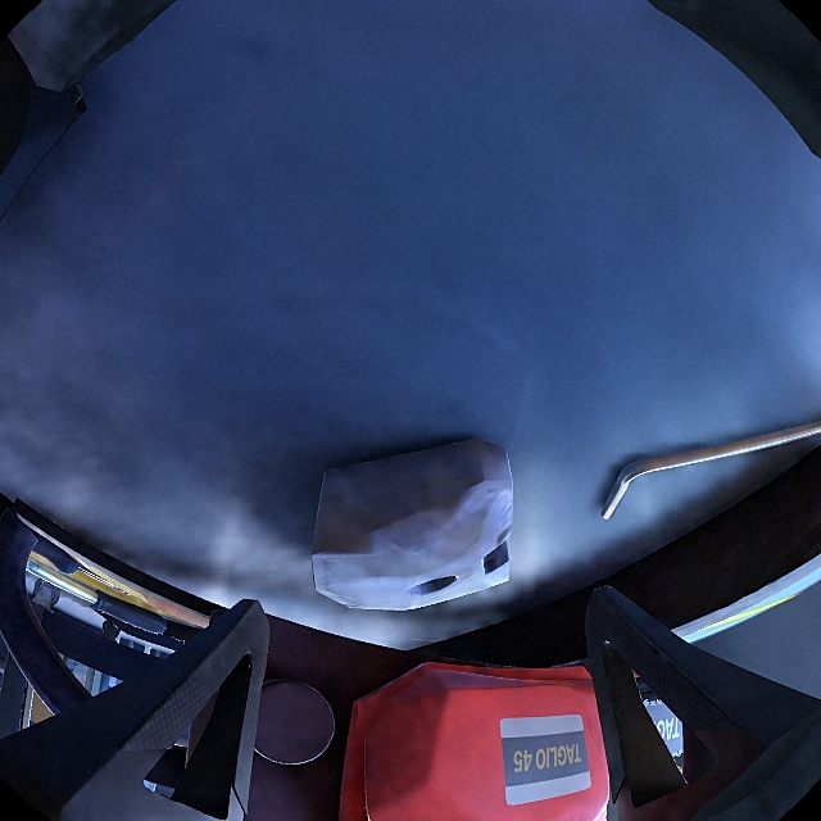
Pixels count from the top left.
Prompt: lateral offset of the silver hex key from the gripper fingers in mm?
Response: Right 84 millimeters.

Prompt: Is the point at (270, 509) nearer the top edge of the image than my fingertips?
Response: Yes.

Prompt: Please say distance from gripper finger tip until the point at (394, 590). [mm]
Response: 16 millimeters.

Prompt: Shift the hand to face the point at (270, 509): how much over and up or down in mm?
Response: Left 51 millimeters; up 10 millimeters.

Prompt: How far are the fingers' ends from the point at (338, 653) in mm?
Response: 90 millimeters.

